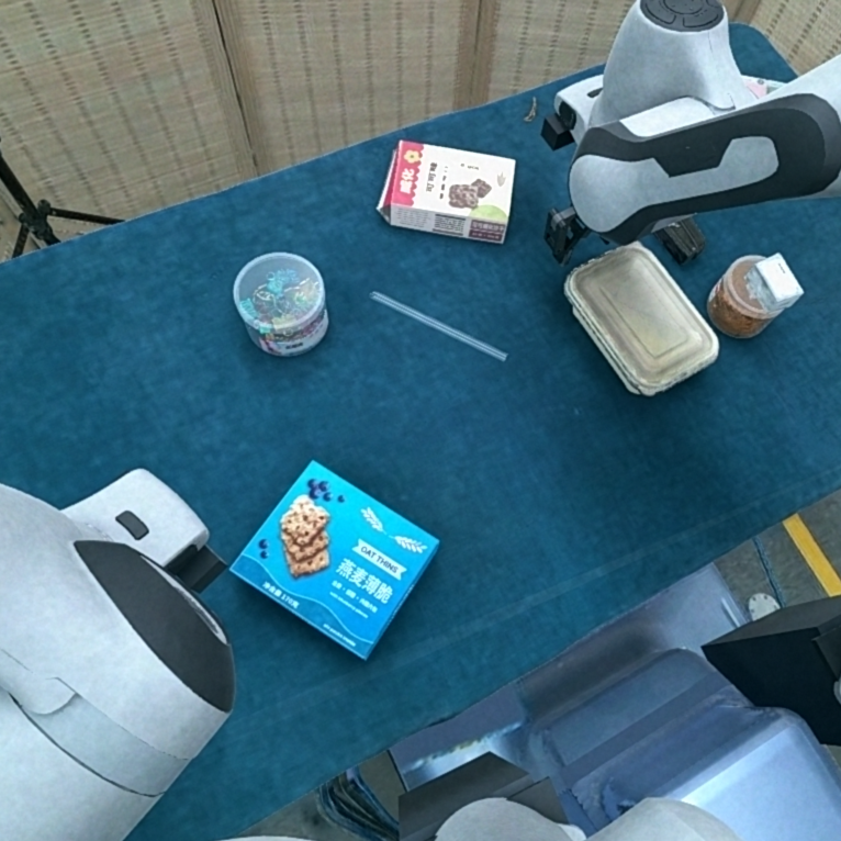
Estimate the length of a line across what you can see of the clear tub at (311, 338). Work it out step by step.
Real size: about 8.8 cm
Opposite edges: (252, 340), (328, 324)
Apparent size = sqrt((328 - 252)^2 + (340 - 324)^2) = 78 px
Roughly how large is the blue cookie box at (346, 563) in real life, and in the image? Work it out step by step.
Real size: about 16.1 cm
Opposite edges: (271, 514), (403, 601)
Apparent size = sqrt((403 - 271)^2 + (601 - 514)^2) = 158 px
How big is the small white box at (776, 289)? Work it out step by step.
Real size: about 6.7 cm
Opposite edges: (759, 261), (787, 307)
Apparent size = sqrt((787 - 759)^2 + (307 - 261)^2) = 54 px
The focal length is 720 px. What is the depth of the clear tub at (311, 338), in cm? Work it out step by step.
Distance from the camera = focal length * real size / apparent size = 720 * 8.8 / 78 = 81.2 cm
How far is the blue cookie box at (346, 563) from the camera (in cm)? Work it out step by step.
Distance from the camera = focal length * real size / apparent size = 720 * 16.1 / 158 = 73.4 cm
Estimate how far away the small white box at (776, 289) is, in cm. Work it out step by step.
Distance from the camera = focal length * real size / apparent size = 720 * 6.7 / 54 = 89.3 cm
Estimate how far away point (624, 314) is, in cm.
84.8
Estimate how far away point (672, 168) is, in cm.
51.6
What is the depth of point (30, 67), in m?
1.211
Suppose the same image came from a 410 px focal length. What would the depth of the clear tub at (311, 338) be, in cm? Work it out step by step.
Distance from the camera = focal length * real size / apparent size = 410 * 8.8 / 78 = 46.3 cm
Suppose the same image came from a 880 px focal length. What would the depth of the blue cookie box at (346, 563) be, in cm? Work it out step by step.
Distance from the camera = focal length * real size / apparent size = 880 * 16.1 / 158 = 89.7 cm
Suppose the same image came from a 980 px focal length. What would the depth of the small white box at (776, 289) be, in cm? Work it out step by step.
Distance from the camera = focal length * real size / apparent size = 980 * 6.7 / 54 = 121.6 cm
